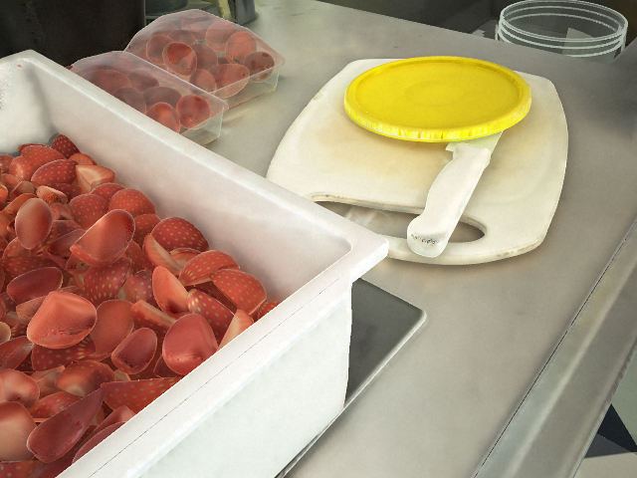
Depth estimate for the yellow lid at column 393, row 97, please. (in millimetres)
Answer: 527 millimetres
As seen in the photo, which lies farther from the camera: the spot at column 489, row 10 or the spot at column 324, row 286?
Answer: the spot at column 489, row 10
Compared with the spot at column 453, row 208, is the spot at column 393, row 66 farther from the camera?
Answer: yes
